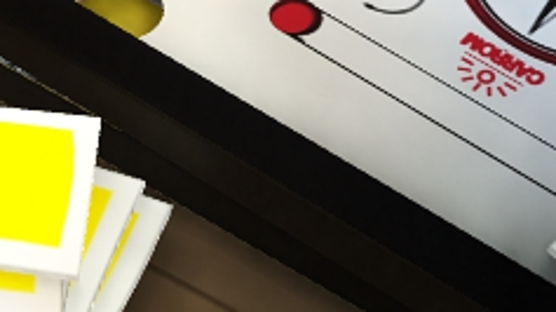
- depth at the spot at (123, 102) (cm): 95.1
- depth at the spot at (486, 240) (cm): 93.3
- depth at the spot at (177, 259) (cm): 96.4
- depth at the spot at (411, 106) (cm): 98.6
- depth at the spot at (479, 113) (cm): 98.8
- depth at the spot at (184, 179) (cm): 96.6
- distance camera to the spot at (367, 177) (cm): 92.7
